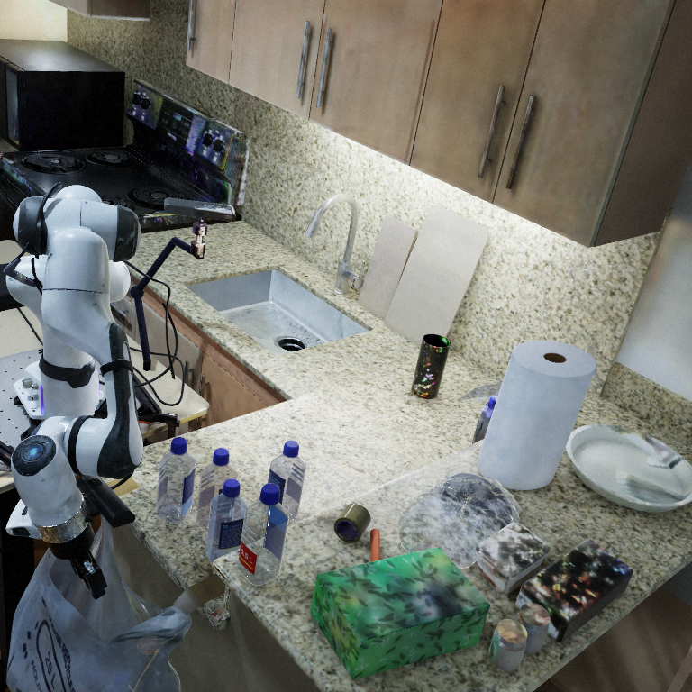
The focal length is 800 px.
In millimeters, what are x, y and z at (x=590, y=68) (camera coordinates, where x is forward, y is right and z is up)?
(1578, 484, 548)

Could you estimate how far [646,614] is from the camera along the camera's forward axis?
1861mm

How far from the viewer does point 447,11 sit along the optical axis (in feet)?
5.927

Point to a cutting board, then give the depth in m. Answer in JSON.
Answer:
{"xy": [444, 284], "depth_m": 2.335}

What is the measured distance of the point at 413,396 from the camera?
215.5cm

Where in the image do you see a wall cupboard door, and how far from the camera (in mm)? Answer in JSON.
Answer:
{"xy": [449, 123], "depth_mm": 1870}

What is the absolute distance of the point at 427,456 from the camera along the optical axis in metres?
1.925

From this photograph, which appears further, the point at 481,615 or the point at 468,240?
the point at 468,240

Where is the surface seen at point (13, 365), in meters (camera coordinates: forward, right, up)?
(2.094, -0.871, -0.051)

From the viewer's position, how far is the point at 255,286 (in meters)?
2.765

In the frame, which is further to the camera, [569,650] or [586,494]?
[586,494]

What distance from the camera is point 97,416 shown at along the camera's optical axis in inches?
77.15

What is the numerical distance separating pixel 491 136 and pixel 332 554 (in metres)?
0.964

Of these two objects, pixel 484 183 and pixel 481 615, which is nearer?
pixel 481 615

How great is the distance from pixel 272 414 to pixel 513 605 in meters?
0.809

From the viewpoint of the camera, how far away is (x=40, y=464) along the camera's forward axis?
123.1 centimetres

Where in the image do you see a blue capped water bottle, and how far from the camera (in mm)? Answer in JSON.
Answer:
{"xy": [177, 498], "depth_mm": 1546}

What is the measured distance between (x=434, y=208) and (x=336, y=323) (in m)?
0.515

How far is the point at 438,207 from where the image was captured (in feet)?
7.651

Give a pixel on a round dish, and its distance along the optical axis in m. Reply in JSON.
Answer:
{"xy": [625, 469], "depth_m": 1.793}

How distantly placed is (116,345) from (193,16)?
1.609 meters
